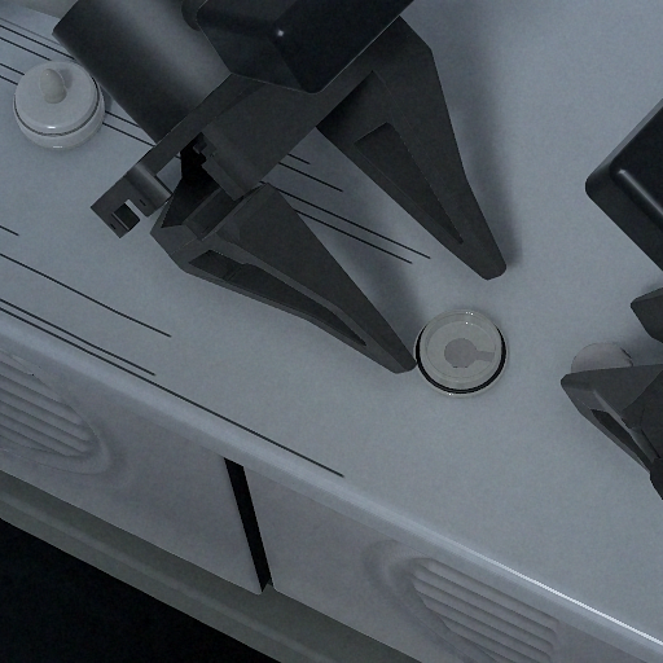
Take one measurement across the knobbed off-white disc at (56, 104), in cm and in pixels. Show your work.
Physical size ≈ 2.9 cm
Edges: (25, 73), (88, 135)
Apparent size = √((88 - 25)² + (135 - 73)²) = 88 px
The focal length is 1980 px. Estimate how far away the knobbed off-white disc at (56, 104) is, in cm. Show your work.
Distance = focal length · physical size / apparent size = 1980 · 2.9 / 88 = 65.2 cm
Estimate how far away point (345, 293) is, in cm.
57.8
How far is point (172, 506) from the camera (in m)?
0.847
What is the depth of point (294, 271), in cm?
56.7
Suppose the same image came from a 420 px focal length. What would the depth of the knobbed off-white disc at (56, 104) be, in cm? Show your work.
Distance = focal length · physical size / apparent size = 420 · 2.9 / 88 = 13.8 cm
